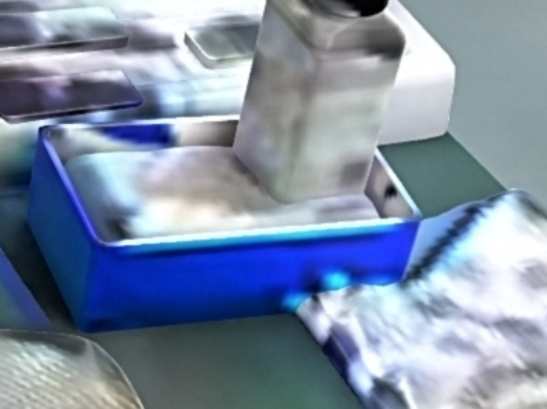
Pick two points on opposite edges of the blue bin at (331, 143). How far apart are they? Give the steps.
Physical span ≈ 14.2 cm
Edges: (37, 139), (388, 104)
Span in the image = √((388 - 37)² + (139 - 104)²) = 353 px
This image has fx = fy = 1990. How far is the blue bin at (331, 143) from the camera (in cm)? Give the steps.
Distance = focal length × physical span / span in the image = 1990 × 14.2 / 353 = 80.1 cm
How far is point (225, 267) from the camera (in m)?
0.789
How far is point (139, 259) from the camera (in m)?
0.768
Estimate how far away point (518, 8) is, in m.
1.280
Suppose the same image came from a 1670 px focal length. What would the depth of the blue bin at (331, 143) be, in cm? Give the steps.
Distance = focal length × physical span / span in the image = 1670 × 14.2 / 353 = 67.2 cm
